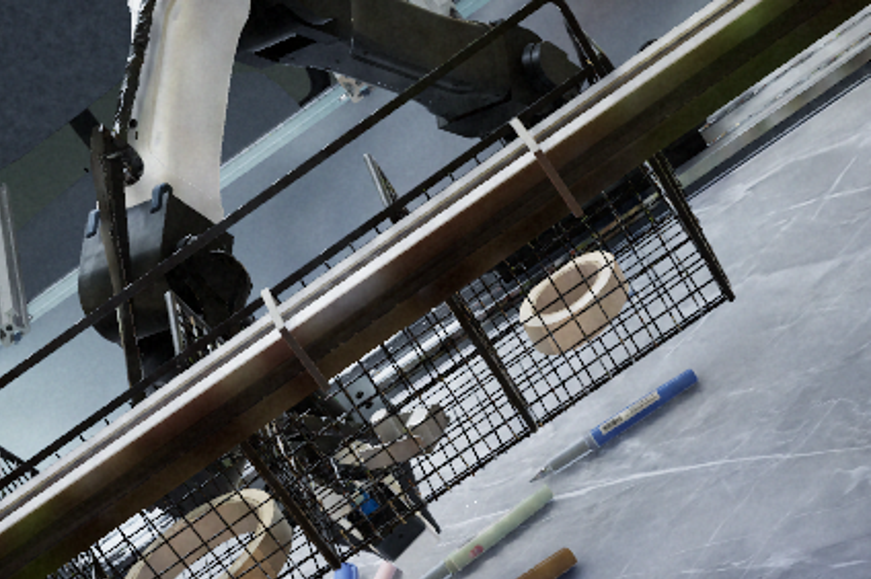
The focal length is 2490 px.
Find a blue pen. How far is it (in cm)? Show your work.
Pixel: (604, 432)
Endpoints: (532, 478), (696, 374)
Size in pixels = √((696 - 532)² + (478 - 374)²) = 194 px
Actual size ≈ 12.4 cm
Distance from the camera = focal length × actual size / size in pixels = 2490 × 12.4 / 194 = 159.2 cm
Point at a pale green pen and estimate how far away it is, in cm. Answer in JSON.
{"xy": [514, 520], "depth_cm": 157.3}
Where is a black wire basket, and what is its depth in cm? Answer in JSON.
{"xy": [600, 66], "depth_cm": 102.3}
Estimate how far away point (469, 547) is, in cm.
157.3
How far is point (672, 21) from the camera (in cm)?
203.1
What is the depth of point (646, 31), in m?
2.046
